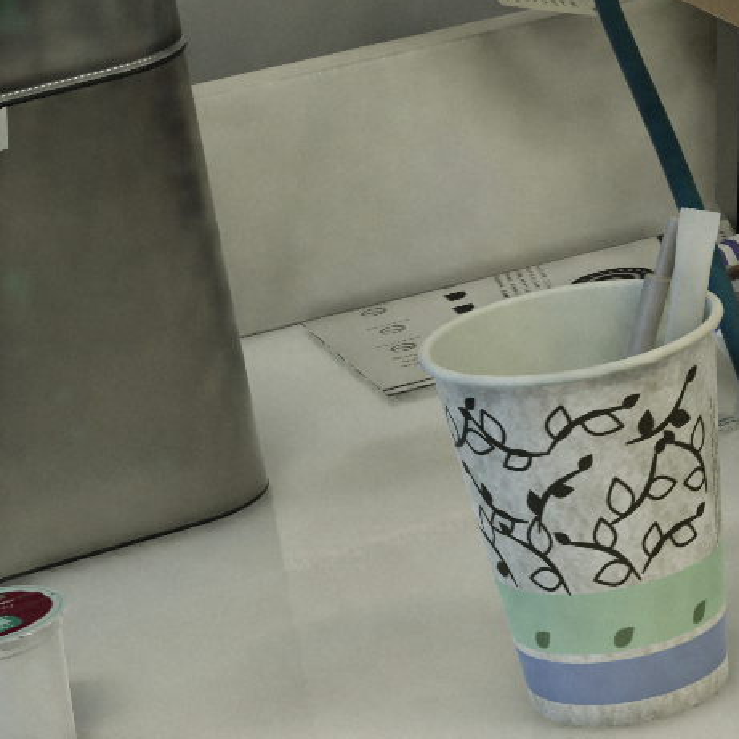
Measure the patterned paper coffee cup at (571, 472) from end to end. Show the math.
Physical size ≈ 13.3 cm
Opposite edges: (569, 285), (576, 724)
Apparent size = sqrt((576 - 569)^2 + (724 - 285)^2) = 439 px
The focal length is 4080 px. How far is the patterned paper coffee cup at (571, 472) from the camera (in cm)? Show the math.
Depth = focal length * physical size / apparent size = 4080 * 13.3 / 439 = 123.6 cm
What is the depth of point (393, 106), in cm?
163.4
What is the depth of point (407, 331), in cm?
160.2
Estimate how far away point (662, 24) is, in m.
1.661
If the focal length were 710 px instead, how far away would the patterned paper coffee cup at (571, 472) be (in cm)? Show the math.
Depth = focal length * physical size / apparent size = 710 * 13.3 / 439 = 21.5 cm
